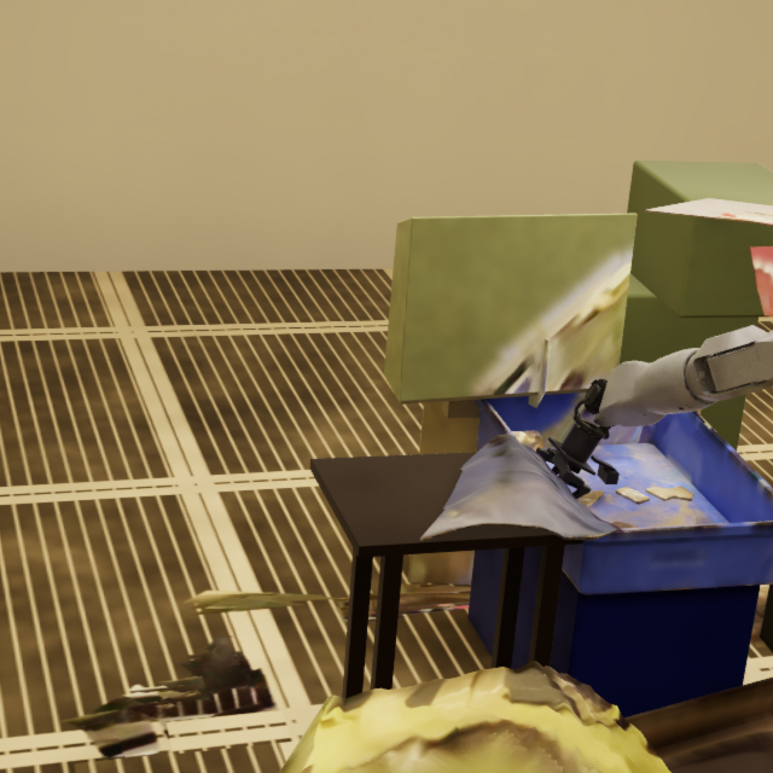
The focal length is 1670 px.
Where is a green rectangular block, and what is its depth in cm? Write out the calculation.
Location: (486, 271)
Edges: (390, 300), (625, 313)
Size in pixels = sqrt((625 - 390)^2 + (313 - 300)^2) = 235 px
Actual size ≈ 45.9 cm
Depth = focal length * actual size / size in pixels = 1670 * 45.9 / 235 = 326.2 cm
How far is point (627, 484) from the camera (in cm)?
322.9
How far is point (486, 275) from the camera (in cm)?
307.2
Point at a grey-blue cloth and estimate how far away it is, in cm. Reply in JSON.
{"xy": [490, 478], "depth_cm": 282.7}
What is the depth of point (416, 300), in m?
3.03
